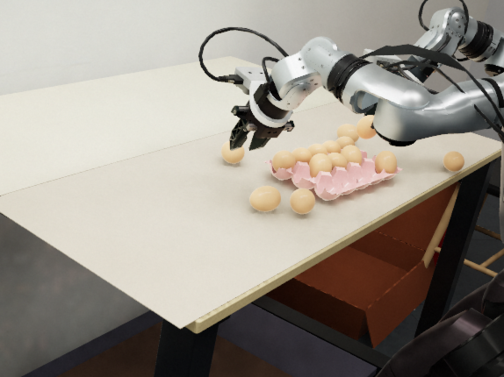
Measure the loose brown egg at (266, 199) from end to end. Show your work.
Real size: about 4.8 cm
Opposite edges: (249, 199), (280, 199)
Apparent size = 280 - 249 = 31 px
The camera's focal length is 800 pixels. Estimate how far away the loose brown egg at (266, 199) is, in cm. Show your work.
Distance from the camera = focal length * real size / apparent size = 800 * 4.8 / 31 = 123.9 cm
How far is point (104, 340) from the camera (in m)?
1.939
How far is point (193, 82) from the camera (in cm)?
184.2
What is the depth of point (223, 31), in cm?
117.1
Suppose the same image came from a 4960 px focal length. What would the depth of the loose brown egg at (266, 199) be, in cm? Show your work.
Distance from the camera = focal length * real size / apparent size = 4960 * 4.8 / 31 = 768.0 cm
